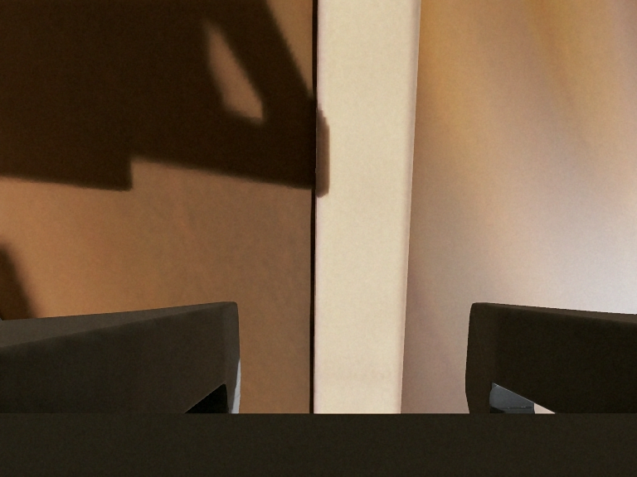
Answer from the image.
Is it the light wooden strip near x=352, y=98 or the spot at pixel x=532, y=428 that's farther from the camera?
light wooden strip near x=352, y=98
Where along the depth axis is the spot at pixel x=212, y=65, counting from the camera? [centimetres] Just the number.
13.7
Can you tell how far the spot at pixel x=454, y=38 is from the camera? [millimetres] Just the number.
136
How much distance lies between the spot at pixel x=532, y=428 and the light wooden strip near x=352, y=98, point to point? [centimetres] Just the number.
11.4
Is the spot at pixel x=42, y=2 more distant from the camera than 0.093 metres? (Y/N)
Y
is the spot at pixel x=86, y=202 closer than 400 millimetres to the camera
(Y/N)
Y
